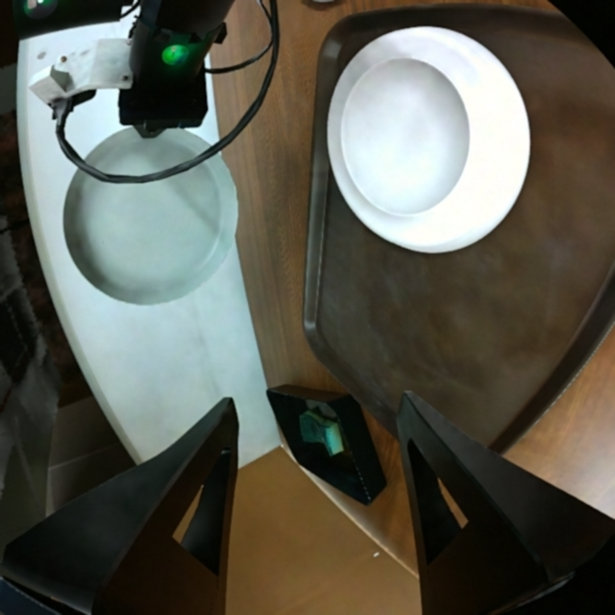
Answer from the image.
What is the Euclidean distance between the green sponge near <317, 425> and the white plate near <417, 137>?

0.447 m.

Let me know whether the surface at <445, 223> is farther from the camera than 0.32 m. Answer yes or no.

No.

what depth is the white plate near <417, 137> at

0.179 m.

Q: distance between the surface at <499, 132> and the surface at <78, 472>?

0.918 m.

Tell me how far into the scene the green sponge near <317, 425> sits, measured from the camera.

0.492 m.

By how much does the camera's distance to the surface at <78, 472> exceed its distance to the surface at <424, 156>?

0.342 m.

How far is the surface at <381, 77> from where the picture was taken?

0.179 m.

